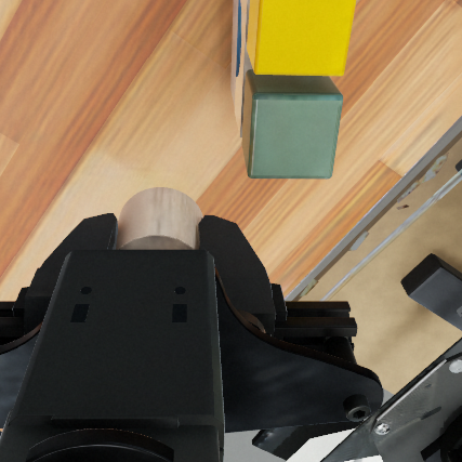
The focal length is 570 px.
Query: From the jaws, how far left or right is the yellow cube near (301, 21) in millimetres? Digits only. Use signs: + is right.
Result: 42
Query: In the wrist cam view, is the yellow cube near (301, 21) up or down from where the gripper points, and by how much in millimetres? Digits only. Use signs: + is up.
Result: 65
Query: Would the hand remain short of the yellow cube near (301, 21) following a 36 millimetres forward move along its axis? Return a boolean.
Result: false
Query: In gripper-forward terms, how far away is the green cube near (300, 120) from the tips in millimetres? Digits only.
Result: 20
Query: The green cube near (300, 120), relative to the gripper: left side or right side?
Result: right
Query: In the picture from the camera on the wrist, what's the up/down difference between the green cube near (300, 120) and the gripper's direction line in millimetres? Digits only. Count up as positive.
Result: 33
